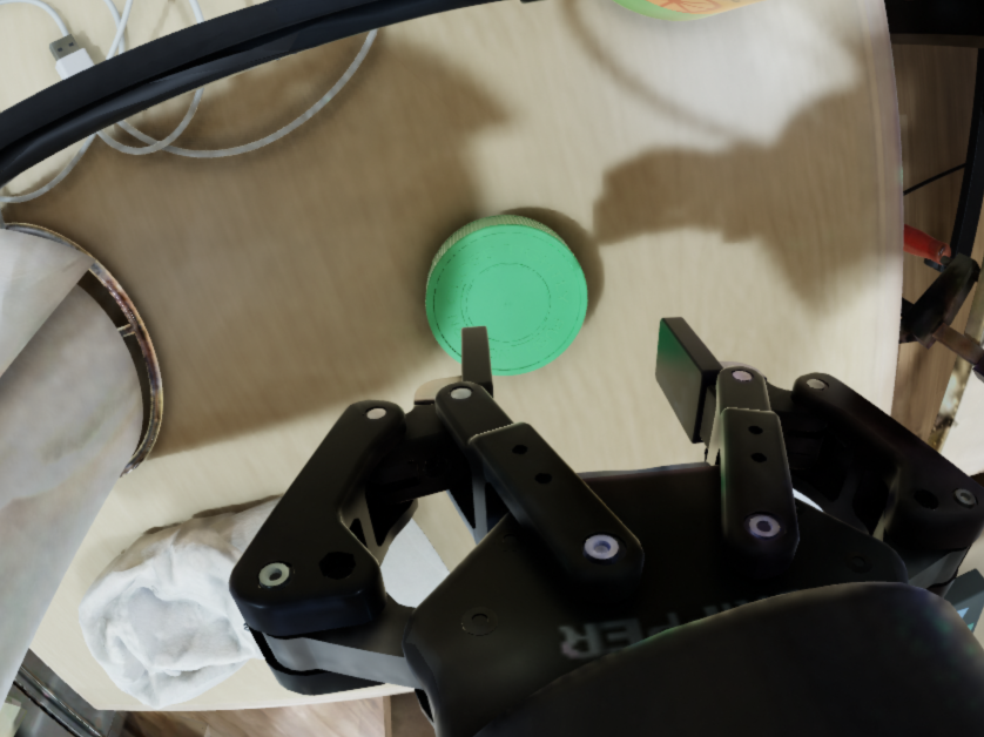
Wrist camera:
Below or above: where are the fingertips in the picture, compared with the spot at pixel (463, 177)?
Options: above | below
below
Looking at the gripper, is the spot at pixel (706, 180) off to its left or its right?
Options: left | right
right
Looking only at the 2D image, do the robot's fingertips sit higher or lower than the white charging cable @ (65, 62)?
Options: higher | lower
lower
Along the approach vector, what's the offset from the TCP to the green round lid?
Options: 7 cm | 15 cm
7 cm
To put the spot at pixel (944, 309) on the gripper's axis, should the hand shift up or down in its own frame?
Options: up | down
down
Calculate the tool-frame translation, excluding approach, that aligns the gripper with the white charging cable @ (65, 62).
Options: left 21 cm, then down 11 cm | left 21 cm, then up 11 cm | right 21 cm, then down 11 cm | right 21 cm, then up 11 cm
left 21 cm, then up 11 cm
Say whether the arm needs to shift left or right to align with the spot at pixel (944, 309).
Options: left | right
right
